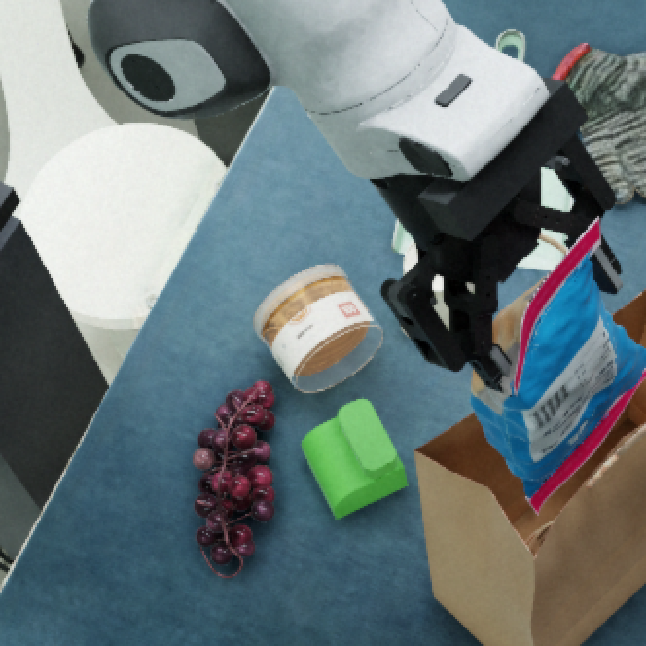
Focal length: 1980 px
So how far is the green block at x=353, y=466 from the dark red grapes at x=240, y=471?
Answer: Best guess: 0.09 metres.
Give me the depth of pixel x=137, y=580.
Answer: Approximately 1.51 metres.
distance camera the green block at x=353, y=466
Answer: About 1.49 metres from the camera.
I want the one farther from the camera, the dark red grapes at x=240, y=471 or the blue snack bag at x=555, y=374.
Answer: That would be the dark red grapes.
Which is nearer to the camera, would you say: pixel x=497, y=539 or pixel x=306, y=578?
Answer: Closer: pixel x=497, y=539
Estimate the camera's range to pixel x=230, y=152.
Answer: That's 2.28 metres.
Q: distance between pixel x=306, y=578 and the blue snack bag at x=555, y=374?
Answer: I get 0.46 metres.
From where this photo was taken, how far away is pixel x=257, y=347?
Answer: The camera is 1.59 metres from pixel x=257, y=347.
